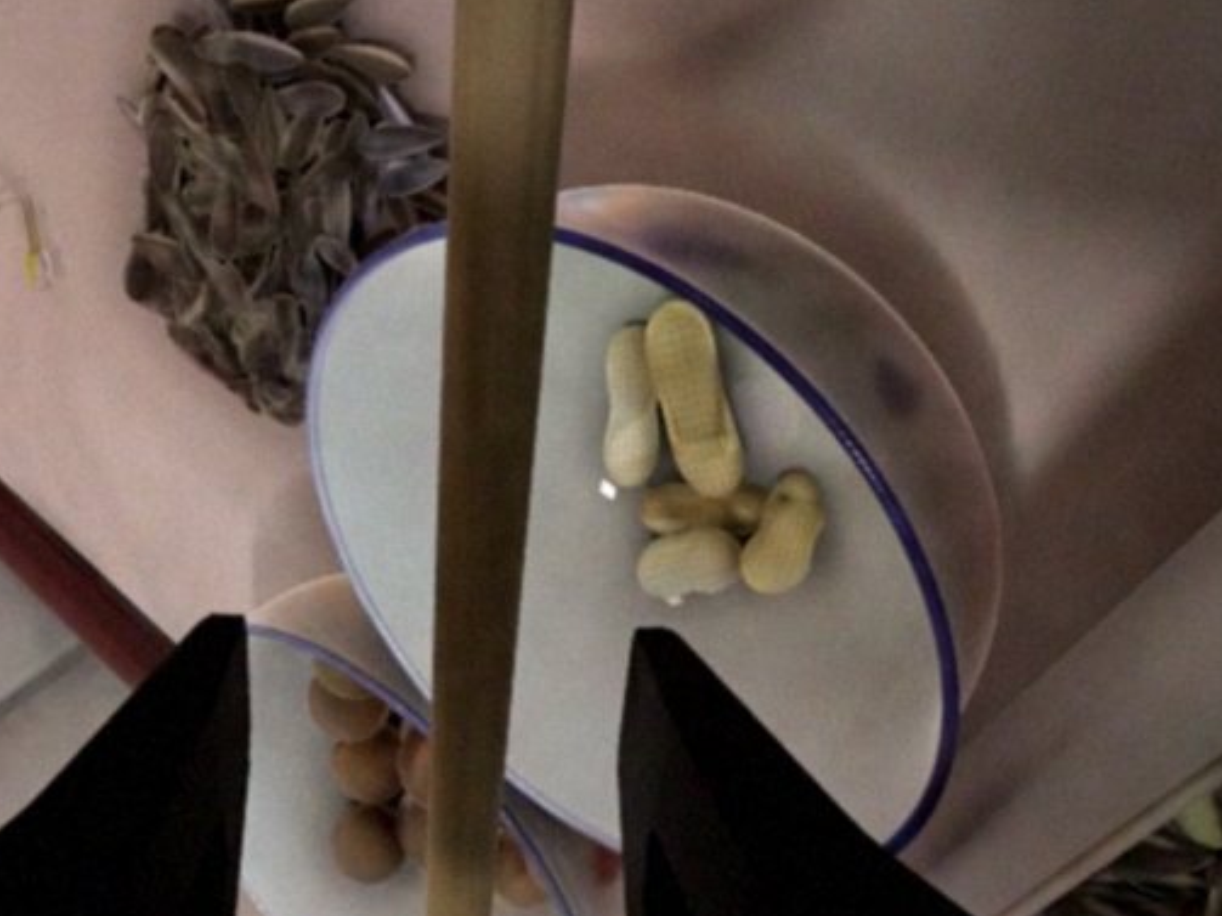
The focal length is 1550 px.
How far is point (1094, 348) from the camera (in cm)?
26.9
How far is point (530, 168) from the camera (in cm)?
9.9
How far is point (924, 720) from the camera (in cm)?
27.1
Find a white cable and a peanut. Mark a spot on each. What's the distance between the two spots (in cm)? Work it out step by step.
White cable: at (37, 258), depth ≈ 46.3 cm
Peanut: at (703, 406), depth ≈ 30.9 cm
Offset across the image ≈ 17.6 cm
Depth offset = 46.3 - 30.9 = 15.4 cm
Total distance = sqrt(offset across the image^2 + depth offset^2) = sqrt(17.6^2 + 15.4^2) = 23.4 cm
